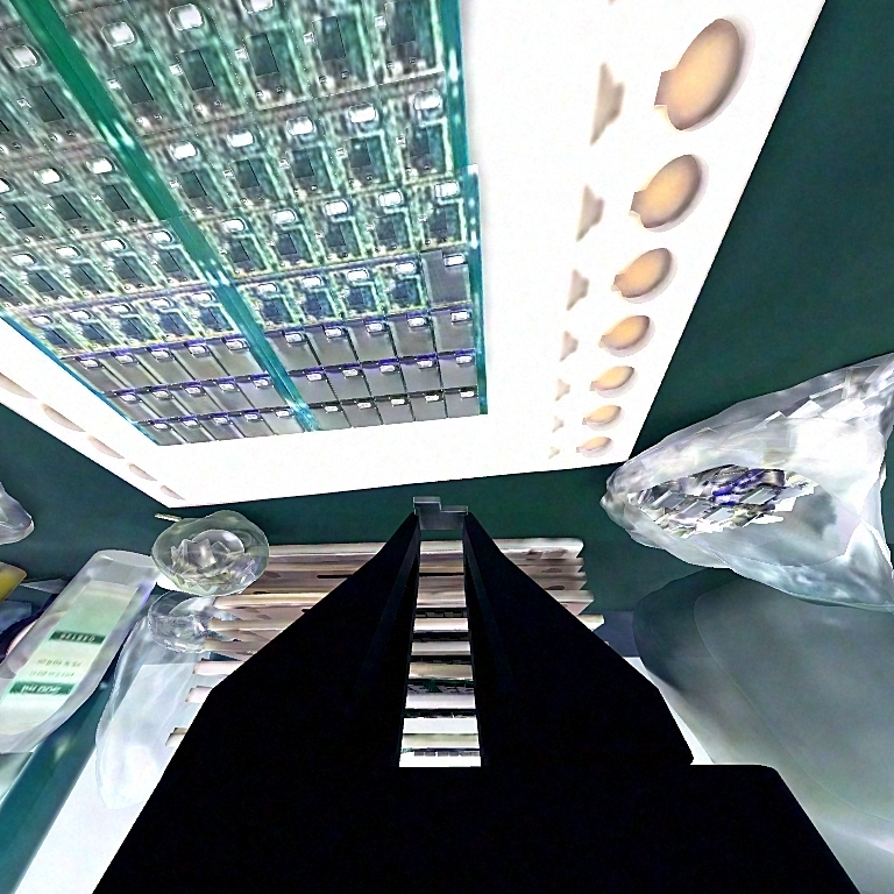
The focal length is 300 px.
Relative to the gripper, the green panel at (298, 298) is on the left.
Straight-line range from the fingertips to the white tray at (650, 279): fourteen centimetres.
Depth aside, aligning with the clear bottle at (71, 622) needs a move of thirty-eight centimetres left and twenty-two centimetres down.
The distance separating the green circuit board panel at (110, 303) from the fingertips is seventeen centimetres.
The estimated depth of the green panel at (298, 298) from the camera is thirteen centimetres.
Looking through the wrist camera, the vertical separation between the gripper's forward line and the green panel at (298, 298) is seven centimetres up.
